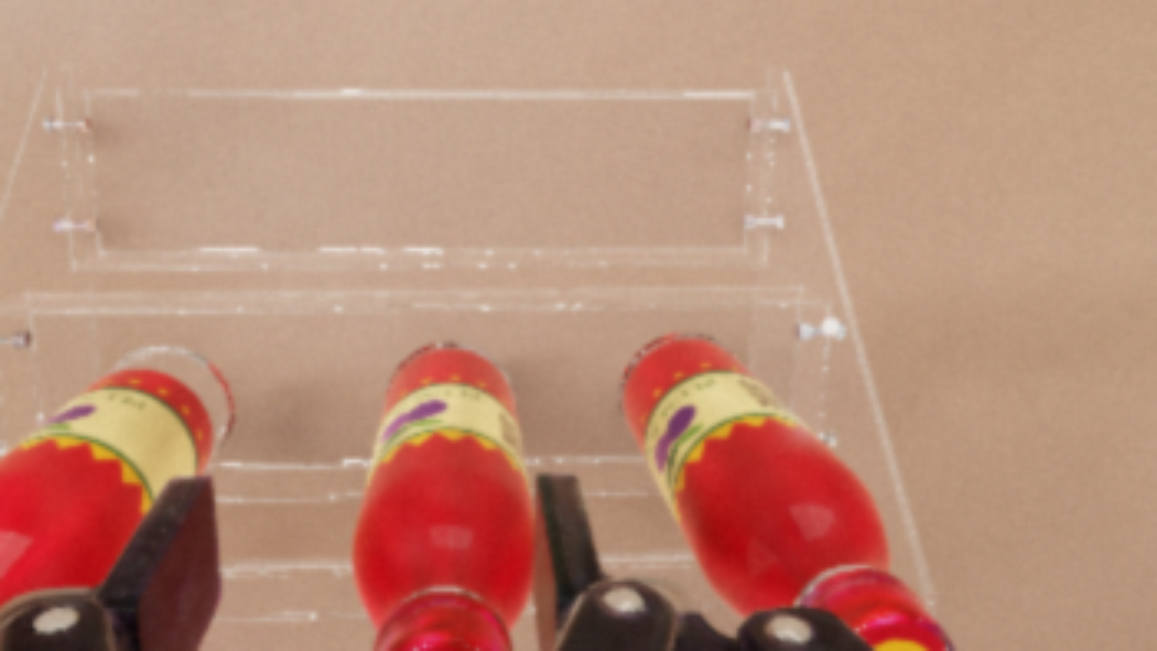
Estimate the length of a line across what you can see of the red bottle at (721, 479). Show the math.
True size ≈ 4.8 cm
Edge pixels: (667, 508), (814, 433)
Size in the image = √((814 − 667)² + (508 − 433)²) = 165 px
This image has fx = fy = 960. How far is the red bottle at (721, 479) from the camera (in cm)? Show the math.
Distance from the camera = focal length × true size ÷ size in the image = 960 × 4.8 ÷ 165 = 27.9 cm
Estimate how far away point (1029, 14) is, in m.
0.426
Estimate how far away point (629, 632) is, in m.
0.107
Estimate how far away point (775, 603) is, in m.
0.221
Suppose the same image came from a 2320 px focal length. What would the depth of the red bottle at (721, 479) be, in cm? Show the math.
Distance from the camera = focal length × true size ÷ size in the image = 2320 × 4.8 ÷ 165 = 67.5 cm
